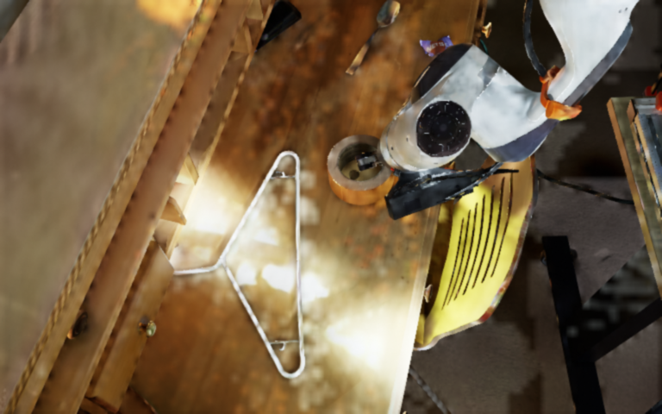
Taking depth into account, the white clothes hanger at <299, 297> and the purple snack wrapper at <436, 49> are 57.6 cm apart.
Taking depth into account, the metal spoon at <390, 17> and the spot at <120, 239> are 85.2 cm apart.
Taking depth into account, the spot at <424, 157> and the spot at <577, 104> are 19.5 cm apart.
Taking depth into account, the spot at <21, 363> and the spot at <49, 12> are 44.6 cm apart.
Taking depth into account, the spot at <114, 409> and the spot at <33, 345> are 25.4 cm apart.
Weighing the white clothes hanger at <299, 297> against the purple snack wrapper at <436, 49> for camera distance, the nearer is the white clothes hanger.
